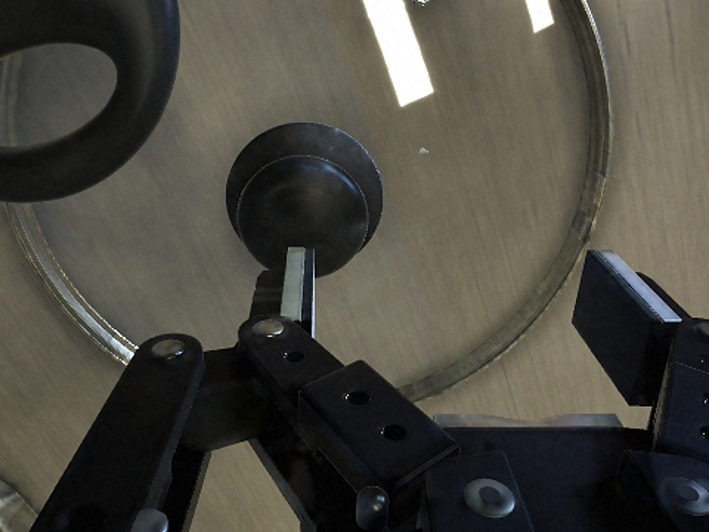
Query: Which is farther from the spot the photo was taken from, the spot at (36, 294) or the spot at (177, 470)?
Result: The more distant is the spot at (36, 294).
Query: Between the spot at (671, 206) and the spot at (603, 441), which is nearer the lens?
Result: It looks like the spot at (603, 441) is nearer.
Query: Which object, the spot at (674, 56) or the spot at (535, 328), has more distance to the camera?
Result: Farther: the spot at (535, 328)
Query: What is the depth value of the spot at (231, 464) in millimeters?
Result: Approximately 333 mm.
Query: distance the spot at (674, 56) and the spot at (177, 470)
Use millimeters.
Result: Roughly 240 mm.
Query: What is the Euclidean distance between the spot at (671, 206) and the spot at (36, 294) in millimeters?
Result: That's roughly 288 mm.
